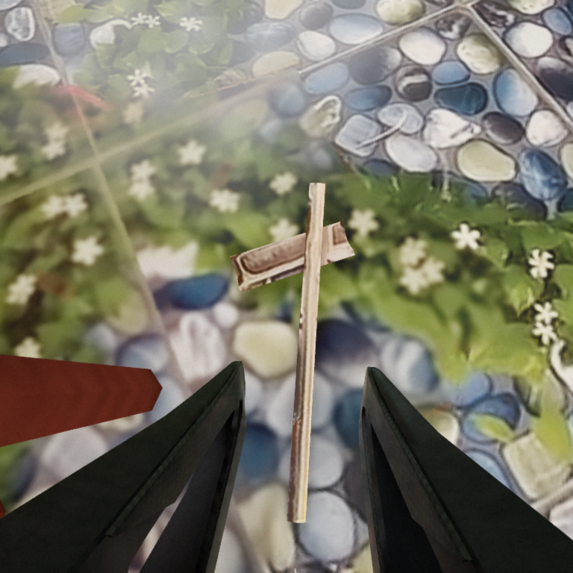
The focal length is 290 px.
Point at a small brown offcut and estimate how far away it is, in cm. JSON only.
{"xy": [268, 261], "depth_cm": 22.8}
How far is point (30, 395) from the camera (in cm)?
12.5
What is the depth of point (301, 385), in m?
0.20
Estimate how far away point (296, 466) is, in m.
0.19
